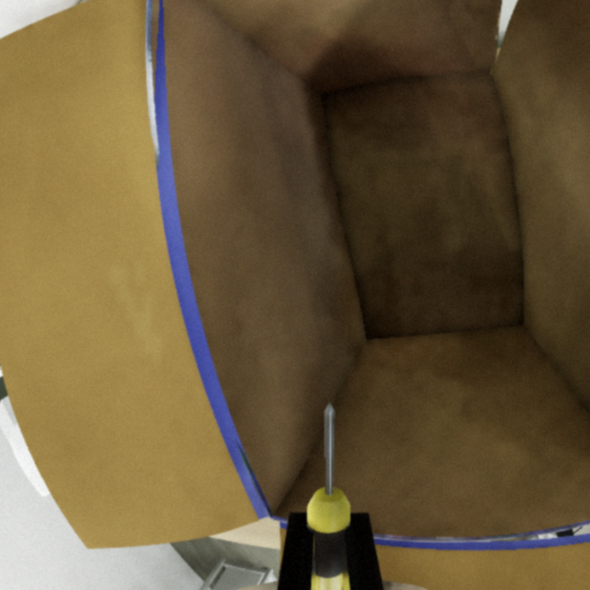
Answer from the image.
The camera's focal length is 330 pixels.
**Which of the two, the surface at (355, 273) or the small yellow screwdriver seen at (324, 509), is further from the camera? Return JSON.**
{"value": "surface at (355, 273)"}

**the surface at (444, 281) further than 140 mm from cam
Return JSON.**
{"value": true}

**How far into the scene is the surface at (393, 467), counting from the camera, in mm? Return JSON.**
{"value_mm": 139}

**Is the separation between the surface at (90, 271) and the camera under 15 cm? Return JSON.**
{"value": true}

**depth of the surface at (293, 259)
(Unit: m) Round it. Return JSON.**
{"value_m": 0.18}

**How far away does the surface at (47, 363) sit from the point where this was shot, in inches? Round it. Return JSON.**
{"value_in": 4}

